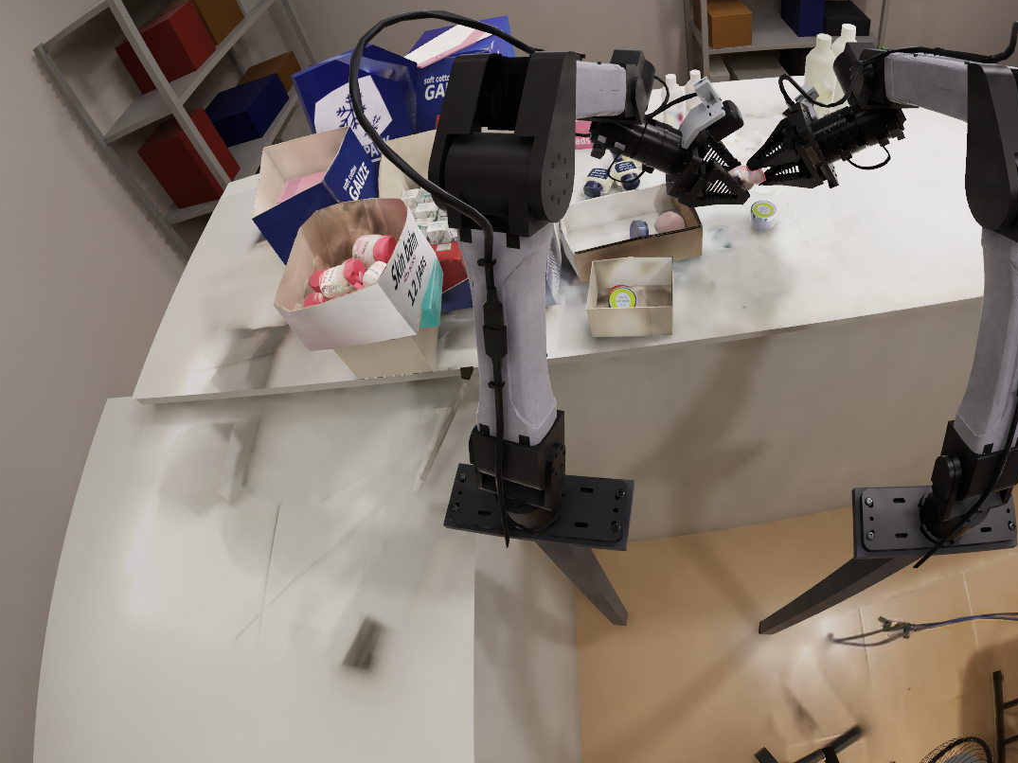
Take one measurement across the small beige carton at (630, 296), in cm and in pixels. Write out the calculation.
True size ≈ 10.4 cm
Edge pixels: (630, 257), (630, 336)
Size in pixels = 336 - 257 = 79 px
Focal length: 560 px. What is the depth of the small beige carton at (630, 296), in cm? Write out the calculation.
Distance from the camera = focal length × true size / size in pixels = 560 × 10.4 / 79 = 73.7 cm
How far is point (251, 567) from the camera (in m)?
0.68
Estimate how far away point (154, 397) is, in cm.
83.0
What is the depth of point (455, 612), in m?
0.61
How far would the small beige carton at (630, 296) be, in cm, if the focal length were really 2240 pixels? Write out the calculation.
Distance from the camera = focal length × true size / size in pixels = 2240 × 10.4 / 79 = 294.9 cm
